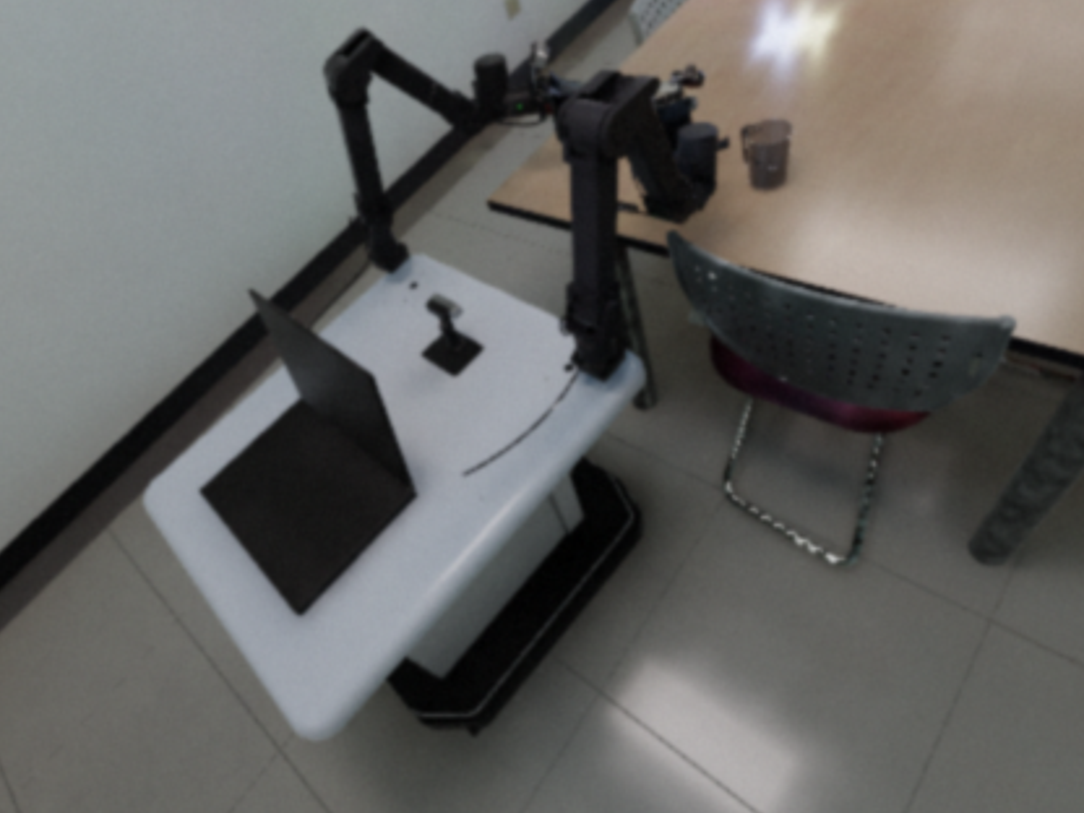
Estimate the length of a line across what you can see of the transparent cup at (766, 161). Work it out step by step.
True size ≈ 12.6 cm
Edges: (766, 120), (766, 192)
Size in pixels = 192 - 120 = 72 px
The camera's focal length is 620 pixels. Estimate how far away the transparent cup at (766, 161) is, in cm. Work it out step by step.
Depth = focal length × true size / size in pixels = 620 × 12.6 / 72 = 108.5 cm
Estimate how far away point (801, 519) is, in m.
1.54
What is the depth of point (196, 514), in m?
1.16
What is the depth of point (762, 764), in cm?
128.5
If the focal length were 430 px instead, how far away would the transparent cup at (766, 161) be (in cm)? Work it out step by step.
Depth = focal length × true size / size in pixels = 430 × 12.6 / 72 = 75.2 cm
